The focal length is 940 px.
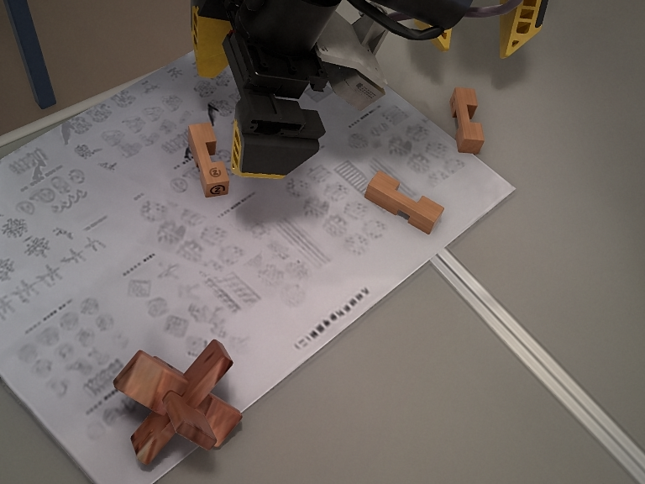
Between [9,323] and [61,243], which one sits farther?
[61,243]

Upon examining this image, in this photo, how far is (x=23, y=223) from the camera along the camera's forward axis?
0.71 m

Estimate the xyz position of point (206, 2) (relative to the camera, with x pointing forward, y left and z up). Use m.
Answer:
(0.683, 0.084, 0.174)

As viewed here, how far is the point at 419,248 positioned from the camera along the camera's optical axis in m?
0.75

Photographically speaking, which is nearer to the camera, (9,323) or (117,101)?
(9,323)

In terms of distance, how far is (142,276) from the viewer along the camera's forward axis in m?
0.70

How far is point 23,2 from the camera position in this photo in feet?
4.95

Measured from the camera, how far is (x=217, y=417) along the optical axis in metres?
0.62

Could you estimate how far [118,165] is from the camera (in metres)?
0.75

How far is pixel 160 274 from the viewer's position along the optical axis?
699 millimetres

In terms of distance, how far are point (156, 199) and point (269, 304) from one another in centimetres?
12.6

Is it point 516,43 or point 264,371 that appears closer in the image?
point 264,371

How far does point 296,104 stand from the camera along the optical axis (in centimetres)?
64.4

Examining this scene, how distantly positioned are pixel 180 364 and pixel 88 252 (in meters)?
0.11

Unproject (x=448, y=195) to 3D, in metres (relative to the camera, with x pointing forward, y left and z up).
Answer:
(0.786, -0.105, 0.039)

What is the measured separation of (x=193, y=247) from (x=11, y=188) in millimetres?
147

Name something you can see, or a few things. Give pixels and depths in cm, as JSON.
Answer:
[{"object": "stool", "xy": [28, 51], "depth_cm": 158.3}, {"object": "wooden burr puzzle", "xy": [187, 398], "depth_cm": 59.5}]

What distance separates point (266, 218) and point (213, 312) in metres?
0.10
